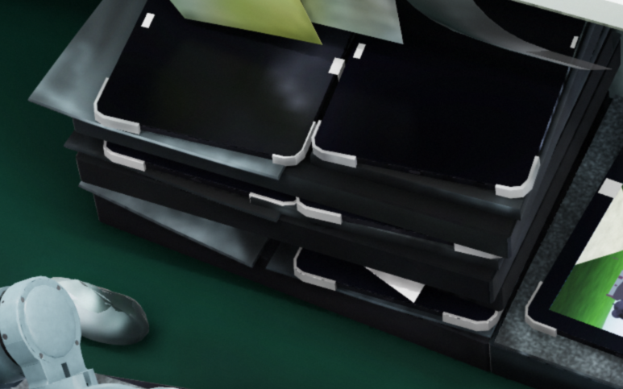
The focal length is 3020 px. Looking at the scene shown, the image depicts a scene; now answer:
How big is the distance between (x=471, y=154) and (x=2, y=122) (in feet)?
1.657

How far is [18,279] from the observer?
2477mm

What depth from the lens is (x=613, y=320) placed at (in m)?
2.334

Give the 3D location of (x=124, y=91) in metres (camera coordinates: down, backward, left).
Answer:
(-0.080, -2.334, 0.145)

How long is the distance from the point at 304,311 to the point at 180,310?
3.95 inches

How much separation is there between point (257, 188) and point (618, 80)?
1.220ft

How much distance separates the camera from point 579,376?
2322 mm

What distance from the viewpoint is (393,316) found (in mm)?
2385

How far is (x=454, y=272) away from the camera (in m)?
2.281

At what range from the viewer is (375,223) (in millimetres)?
2291

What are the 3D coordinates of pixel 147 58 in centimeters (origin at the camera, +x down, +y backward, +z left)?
(-10.6, -235.3, 12.8)

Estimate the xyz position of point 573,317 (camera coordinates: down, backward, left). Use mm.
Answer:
(96, -2340, -203)

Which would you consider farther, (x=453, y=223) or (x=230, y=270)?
(x=230, y=270)

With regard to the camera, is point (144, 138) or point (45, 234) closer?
point (144, 138)

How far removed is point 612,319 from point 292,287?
26.6 centimetres

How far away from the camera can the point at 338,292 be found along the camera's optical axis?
7.875 ft

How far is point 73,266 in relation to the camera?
2.480 m

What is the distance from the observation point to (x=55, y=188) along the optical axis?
8.311 ft

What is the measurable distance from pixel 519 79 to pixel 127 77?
30.4 cm

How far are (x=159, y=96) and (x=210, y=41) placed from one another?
6.6cm
